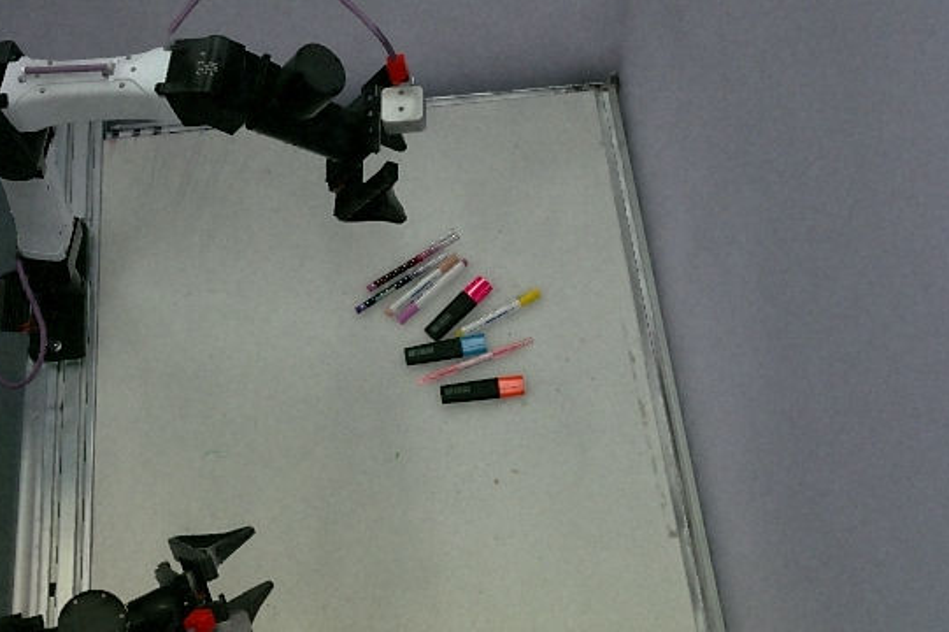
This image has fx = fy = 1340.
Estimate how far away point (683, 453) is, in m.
1.656
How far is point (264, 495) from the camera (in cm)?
163.4
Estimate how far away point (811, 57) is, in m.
1.069
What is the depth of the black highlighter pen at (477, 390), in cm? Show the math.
Actual span ≈ 7.5 cm
Edges: (440, 394), (499, 388)
Apparent span = √((499 − 440)² + (394 − 388)²) = 59 px
Distance from the camera = focal length × actual span ÷ apparent span = 1340 × 7.5 ÷ 59 = 170.3 cm
